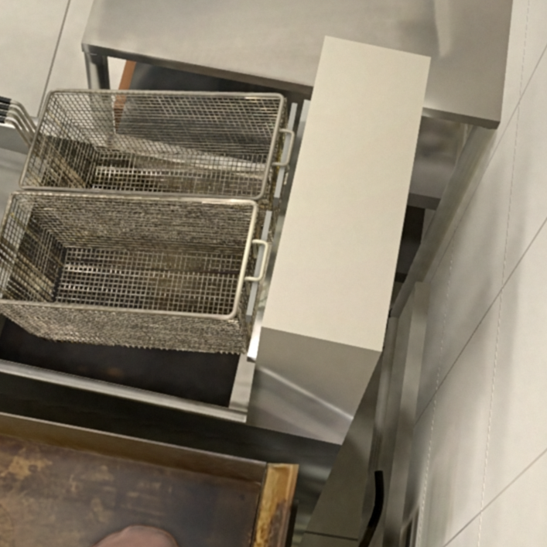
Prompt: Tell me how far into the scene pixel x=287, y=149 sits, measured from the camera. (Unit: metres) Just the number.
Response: 1.39

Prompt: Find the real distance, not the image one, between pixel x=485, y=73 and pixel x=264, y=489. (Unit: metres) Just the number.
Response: 0.82

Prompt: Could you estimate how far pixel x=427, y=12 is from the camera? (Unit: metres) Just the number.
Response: 1.86

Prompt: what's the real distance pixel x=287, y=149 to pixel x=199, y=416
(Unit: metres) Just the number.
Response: 0.38

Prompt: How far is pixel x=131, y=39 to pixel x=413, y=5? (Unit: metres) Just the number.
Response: 0.47

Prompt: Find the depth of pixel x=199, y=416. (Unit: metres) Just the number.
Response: 1.49

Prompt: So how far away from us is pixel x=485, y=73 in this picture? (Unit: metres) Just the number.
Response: 1.81

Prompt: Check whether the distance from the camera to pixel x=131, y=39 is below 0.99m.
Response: no

